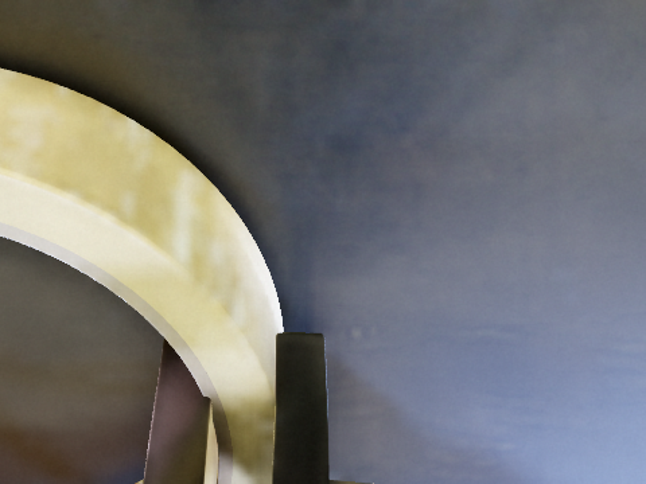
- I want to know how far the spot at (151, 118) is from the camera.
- roughly 13.9 cm
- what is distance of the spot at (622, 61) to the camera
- roughly 13.6 cm
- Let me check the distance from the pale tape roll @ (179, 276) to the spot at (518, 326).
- roughly 6.2 cm
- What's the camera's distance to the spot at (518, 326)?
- roughly 16.0 cm
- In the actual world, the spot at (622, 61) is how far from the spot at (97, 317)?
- roughly 8.5 cm
